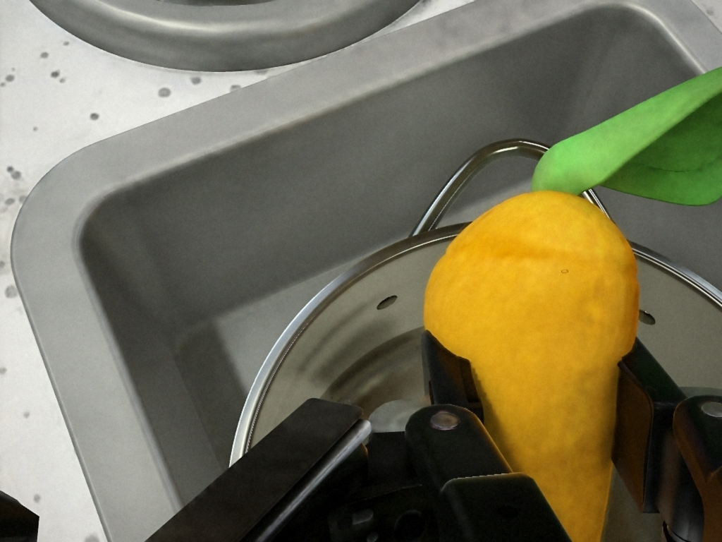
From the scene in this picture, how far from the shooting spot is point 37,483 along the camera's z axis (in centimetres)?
16.6

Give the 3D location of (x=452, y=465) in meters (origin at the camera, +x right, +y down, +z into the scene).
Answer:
(0.013, 0.027, 0.114)

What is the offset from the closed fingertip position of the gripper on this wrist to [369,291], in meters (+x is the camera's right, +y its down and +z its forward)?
(-0.032, -0.014, 0.029)

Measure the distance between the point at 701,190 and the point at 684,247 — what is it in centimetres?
6.2

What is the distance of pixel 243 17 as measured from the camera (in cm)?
20.6

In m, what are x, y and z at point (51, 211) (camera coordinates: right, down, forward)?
(-0.071, -0.014, 0.191)

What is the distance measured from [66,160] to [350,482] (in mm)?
119

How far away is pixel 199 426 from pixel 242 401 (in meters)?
0.017

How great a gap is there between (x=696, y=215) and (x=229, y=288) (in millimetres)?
134

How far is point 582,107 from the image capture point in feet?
0.835

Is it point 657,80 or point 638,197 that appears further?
point 638,197

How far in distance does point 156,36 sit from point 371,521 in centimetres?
13.8

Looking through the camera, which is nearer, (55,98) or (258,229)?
(55,98)

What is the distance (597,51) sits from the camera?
0.777 ft

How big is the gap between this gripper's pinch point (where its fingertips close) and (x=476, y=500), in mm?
77

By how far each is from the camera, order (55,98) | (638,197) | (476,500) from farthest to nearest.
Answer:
(638,197) → (55,98) → (476,500)

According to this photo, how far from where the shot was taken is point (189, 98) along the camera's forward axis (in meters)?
0.209

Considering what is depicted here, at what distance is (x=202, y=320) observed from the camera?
253 millimetres

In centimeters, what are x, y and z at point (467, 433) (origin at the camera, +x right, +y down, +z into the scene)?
(1.6, 2.4, 12.3)

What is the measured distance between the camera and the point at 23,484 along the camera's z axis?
0.165 m

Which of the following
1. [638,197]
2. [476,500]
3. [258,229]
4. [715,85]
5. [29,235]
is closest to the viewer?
[476,500]

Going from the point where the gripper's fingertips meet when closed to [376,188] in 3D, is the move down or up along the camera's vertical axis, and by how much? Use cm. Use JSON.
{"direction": "up", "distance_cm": 4.3}

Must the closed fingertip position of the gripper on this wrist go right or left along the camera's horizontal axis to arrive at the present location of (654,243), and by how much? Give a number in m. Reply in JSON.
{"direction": "right", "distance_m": 0.055}

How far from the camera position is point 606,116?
0.825 ft

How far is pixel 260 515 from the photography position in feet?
0.327

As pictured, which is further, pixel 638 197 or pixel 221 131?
pixel 638 197

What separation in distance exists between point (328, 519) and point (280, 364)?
0.225 ft
